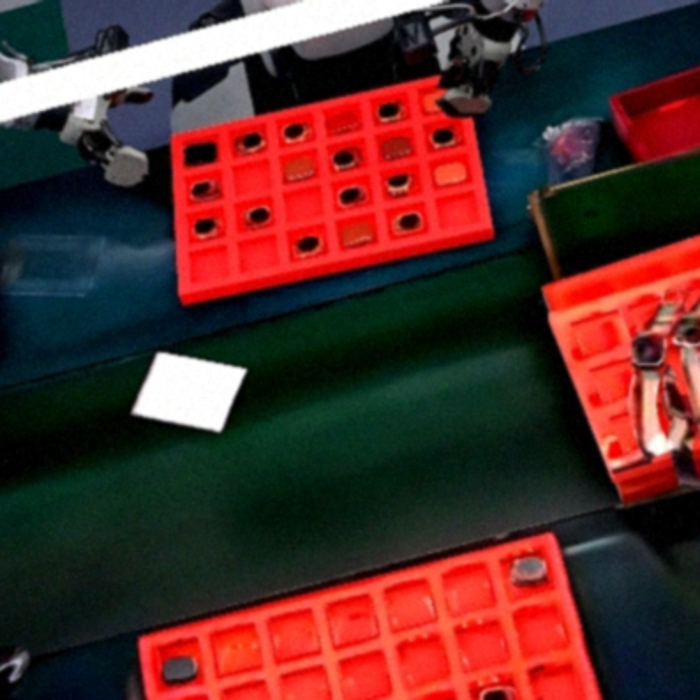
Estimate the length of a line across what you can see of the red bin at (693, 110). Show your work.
Real size: about 9.4 cm
Edges: (675, 76), (698, 146)
Apparent size = sqrt((698 - 675)^2 + (146 - 76)^2) = 74 px
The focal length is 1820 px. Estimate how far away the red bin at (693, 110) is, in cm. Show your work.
Depth = focal length * real size / apparent size = 1820 * 9.4 / 74 = 231.2 cm
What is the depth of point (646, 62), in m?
2.399
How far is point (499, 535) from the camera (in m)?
2.049
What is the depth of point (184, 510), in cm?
215.0
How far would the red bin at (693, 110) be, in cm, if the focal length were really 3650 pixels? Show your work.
Depth = focal length * real size / apparent size = 3650 * 9.4 / 74 = 463.6 cm
